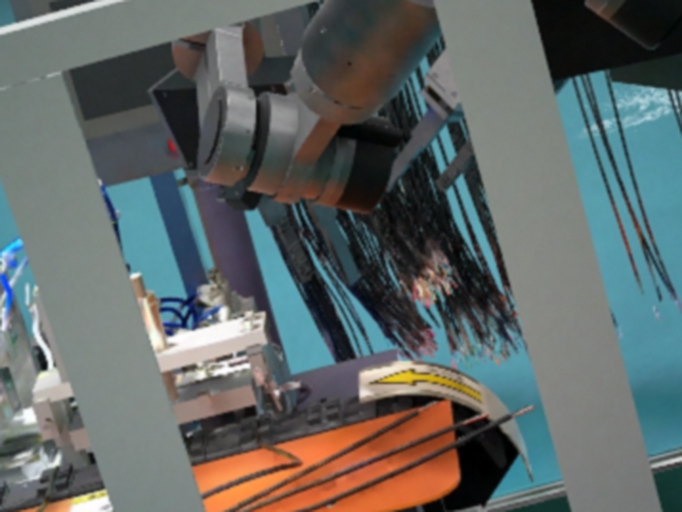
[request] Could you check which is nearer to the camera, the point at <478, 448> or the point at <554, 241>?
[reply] the point at <554, 241>
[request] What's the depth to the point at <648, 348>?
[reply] 11.0 feet
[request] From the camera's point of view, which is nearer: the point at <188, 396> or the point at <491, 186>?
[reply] the point at <491, 186>
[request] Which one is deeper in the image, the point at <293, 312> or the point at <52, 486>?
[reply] the point at <293, 312>
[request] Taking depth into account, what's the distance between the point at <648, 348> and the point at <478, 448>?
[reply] 5.7 feet
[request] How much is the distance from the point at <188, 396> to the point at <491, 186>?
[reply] 2.5 feet
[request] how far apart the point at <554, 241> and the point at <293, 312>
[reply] 10.1 feet
